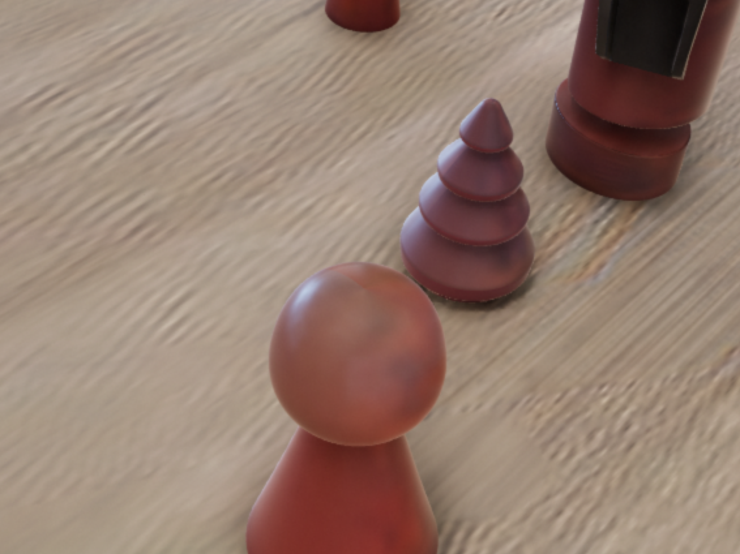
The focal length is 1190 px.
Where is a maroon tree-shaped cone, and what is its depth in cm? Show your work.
Location: (483, 213)
Edges: (441, 297), (515, 153)
Span in pixels = √((515 - 441)² + (297 - 153)²) = 162 px
Real span ≈ 4.0 cm
Distance = focal length · real span / span in pixels = 1190 · 4.0 / 162 = 29.4 cm
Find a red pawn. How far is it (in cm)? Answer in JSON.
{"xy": [353, 469], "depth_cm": 21.6}
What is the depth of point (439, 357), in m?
0.201
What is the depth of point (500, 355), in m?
0.289
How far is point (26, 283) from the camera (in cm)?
28.7
